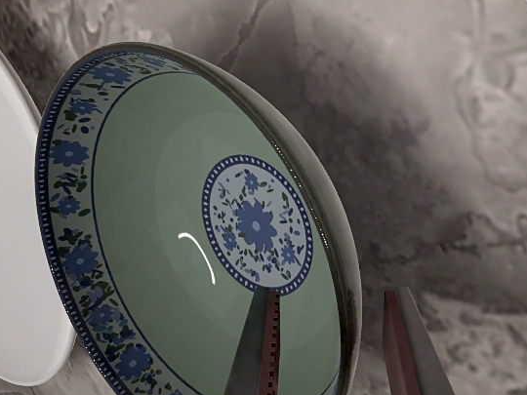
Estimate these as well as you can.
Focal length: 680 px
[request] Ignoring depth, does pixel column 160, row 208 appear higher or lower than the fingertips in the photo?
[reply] Higher
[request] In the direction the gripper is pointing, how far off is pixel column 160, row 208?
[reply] About 0.087 meters
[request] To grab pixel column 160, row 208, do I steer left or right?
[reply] Left
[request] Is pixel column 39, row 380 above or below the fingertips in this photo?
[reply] Below
